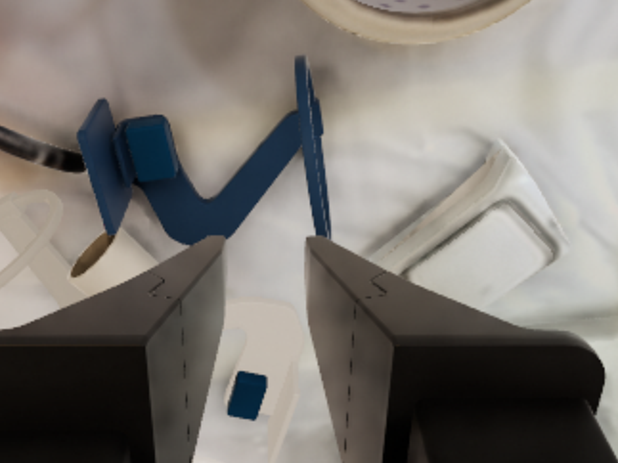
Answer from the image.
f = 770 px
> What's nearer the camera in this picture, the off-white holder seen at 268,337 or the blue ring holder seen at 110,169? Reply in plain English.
For the off-white holder seen at 268,337 versus the blue ring holder seen at 110,169, closer to the camera is the blue ring holder.
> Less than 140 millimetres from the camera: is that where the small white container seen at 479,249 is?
No.
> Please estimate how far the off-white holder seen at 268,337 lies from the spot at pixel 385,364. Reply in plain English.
As the crow flies, the off-white holder seen at 268,337 to the spot at pixel 385,364 is 209 millimetres.
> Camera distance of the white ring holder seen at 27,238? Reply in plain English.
The depth at the white ring holder seen at 27,238 is 281 millimetres.
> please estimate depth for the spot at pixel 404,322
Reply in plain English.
In camera coordinates, the spot at pixel 404,322 has a depth of 111 millimetres.
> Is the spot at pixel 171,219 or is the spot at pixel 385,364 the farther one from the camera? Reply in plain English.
Of the spot at pixel 171,219 and the spot at pixel 385,364, the more distant from the viewpoint is the spot at pixel 171,219.
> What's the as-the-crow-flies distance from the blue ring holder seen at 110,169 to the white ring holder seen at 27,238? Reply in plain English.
Between the blue ring holder seen at 110,169 and the white ring holder seen at 27,238, the distance is 51 millimetres.
